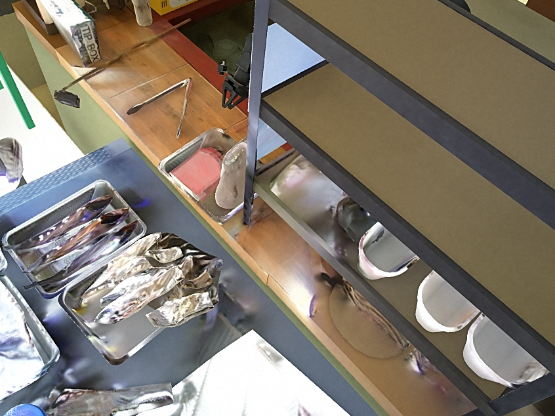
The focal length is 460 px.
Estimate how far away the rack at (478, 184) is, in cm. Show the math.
True span: about 65.5 cm
Edge pixels: (378, 311), (537, 53)
Span in the image = sqrt((537 - 378)^2 + (311 - 53)^2) = 303 px
Depth = focal length * true span / span in the image = 460 * 65.5 / 303 = 99.4 cm
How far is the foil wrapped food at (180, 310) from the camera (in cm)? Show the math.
True span: about 18.5 cm
Edge pixels: (152, 324), (211, 296)
Span in the image = sqrt((211 - 152)^2 + (324 - 296)^2) = 65 px
Depth = focal length * true span / span in the image = 460 * 18.5 / 65 = 130.9 cm
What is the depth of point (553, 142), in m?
0.72
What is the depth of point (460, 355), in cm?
110.7
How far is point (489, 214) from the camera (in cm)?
97.7
